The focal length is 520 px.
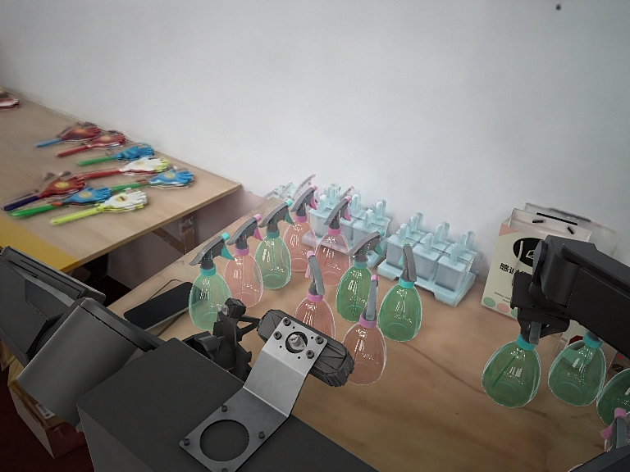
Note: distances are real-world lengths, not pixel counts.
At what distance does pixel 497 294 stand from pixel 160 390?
85.8cm

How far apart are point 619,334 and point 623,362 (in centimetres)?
48.8

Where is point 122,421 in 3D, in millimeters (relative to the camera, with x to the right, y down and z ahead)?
(-161, 156, 437)

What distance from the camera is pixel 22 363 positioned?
607mm

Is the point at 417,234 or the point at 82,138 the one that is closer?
the point at 417,234

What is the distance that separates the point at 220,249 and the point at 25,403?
1.060 metres

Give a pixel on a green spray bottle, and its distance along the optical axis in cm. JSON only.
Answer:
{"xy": [403, 316], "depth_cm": 102.0}

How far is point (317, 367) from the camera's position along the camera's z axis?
1.487 ft

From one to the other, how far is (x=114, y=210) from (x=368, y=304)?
0.844m

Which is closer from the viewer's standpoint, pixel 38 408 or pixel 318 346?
pixel 318 346

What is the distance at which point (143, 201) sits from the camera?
4.811ft

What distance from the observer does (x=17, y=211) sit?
138.0cm

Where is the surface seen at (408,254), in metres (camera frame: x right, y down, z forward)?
(0.179, 0.035, 1.001)

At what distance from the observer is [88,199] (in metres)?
1.431

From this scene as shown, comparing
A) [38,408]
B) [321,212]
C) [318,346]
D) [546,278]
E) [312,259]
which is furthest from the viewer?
[38,408]

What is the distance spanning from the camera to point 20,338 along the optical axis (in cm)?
60.4

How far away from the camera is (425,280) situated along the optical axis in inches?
47.50

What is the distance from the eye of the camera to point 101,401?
0.453 meters

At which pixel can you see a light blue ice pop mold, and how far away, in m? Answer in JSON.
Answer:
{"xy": [448, 270], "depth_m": 1.154}
